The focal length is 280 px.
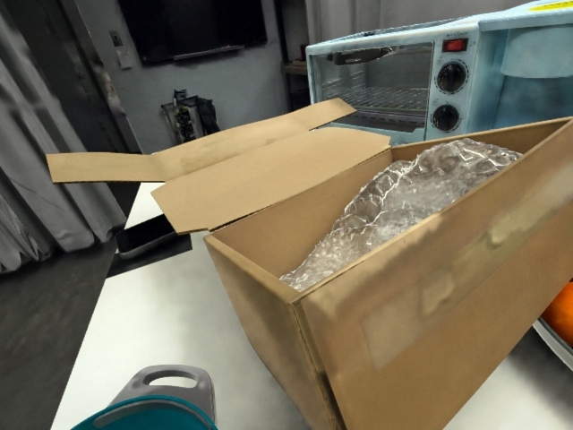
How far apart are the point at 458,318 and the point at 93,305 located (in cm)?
174.2

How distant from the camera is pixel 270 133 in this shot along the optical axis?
44.1cm

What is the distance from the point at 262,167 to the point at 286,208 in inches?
3.83

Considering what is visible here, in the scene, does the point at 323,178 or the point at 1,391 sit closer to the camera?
the point at 323,178

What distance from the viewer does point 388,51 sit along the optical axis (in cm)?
42.7

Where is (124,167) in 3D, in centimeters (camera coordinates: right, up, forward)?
(-19.9, 5.8, 34.7)

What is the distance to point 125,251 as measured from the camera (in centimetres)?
39.7

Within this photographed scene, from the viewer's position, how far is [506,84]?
44.0 centimetres

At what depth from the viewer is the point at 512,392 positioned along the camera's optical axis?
0.194m

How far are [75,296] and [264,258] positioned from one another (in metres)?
1.739

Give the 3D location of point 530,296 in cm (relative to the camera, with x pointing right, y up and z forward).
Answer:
(14.8, -5.0, 17.2)

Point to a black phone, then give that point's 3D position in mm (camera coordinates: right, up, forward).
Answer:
(136, 240), at (-220, -37, 416)

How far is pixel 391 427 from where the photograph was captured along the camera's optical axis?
4.90 inches

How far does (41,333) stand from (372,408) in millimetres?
1776

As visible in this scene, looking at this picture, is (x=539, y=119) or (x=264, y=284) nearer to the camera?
(x=264, y=284)

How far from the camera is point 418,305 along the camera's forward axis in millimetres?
123

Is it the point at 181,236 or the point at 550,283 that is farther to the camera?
the point at 181,236

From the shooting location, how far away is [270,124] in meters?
0.458
